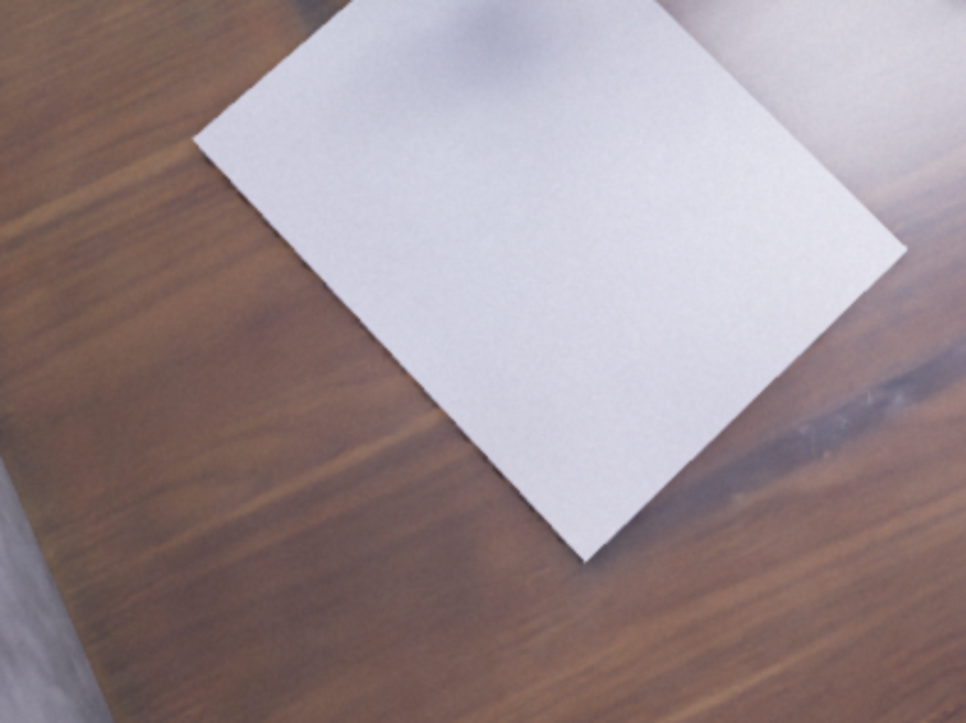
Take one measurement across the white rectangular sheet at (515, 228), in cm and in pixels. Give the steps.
Real size: about 21.5 cm
Endpoints: (389, 350), (703, 49)
Apparent size = sqrt((703 - 389)^2 + (350 - 49)^2) = 435 px
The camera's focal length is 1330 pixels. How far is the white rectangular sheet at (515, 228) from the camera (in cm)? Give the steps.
Depth = focal length * real size / apparent size = 1330 * 21.5 / 435 = 65.7 cm
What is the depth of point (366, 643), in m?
0.610
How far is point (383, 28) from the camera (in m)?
0.664
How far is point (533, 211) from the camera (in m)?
0.646
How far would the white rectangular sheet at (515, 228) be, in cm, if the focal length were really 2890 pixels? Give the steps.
Depth = focal length * real size / apparent size = 2890 * 21.5 / 435 = 142.8 cm
